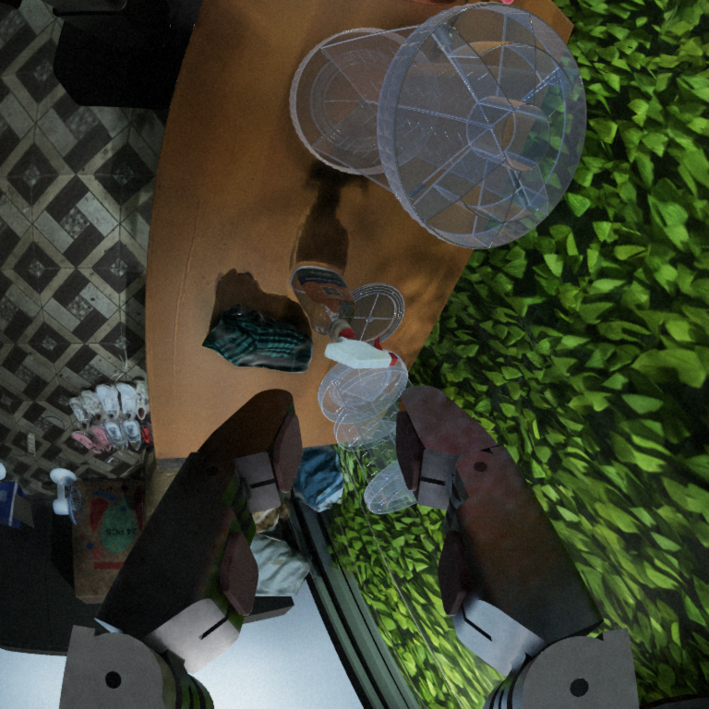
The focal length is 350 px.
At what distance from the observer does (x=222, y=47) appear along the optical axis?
31.1 centimetres

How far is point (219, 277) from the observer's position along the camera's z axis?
21.39 inches

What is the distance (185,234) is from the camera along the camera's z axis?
470mm

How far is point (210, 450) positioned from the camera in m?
0.128

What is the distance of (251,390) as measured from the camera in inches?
29.26

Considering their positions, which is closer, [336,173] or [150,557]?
[150,557]

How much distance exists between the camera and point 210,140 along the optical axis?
396 mm

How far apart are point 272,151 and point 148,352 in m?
0.409

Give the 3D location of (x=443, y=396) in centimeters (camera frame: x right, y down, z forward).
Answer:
(4.1, 1.9, 15.8)

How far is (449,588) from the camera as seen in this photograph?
0.090m

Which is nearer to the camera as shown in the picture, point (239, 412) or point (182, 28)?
point (239, 412)

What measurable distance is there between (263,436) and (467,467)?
0.079 meters

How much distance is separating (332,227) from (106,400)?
1.702 m

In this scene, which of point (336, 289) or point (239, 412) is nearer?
point (239, 412)

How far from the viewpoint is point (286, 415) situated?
0.496ft

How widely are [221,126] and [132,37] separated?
1.710ft

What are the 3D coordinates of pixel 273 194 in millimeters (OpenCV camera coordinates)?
(-122, -243, 489)

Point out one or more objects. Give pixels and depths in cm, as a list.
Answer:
- green plaid cloth (234,342): 57.6 cm
- clear round tray (515,87): 20.7 cm
- white sneaker (109,390): 156.3 cm
